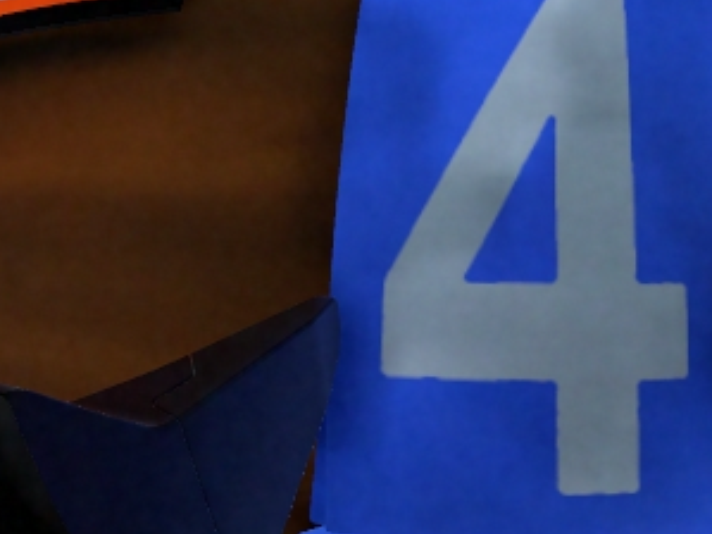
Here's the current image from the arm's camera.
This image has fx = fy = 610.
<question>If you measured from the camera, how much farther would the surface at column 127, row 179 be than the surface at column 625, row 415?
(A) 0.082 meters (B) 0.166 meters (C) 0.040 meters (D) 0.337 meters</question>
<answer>A</answer>
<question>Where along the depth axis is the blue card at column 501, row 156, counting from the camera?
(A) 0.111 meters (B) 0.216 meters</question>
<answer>A</answer>
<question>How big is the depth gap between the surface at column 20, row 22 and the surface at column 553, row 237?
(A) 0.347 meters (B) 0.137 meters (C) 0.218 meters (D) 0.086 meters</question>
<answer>D</answer>
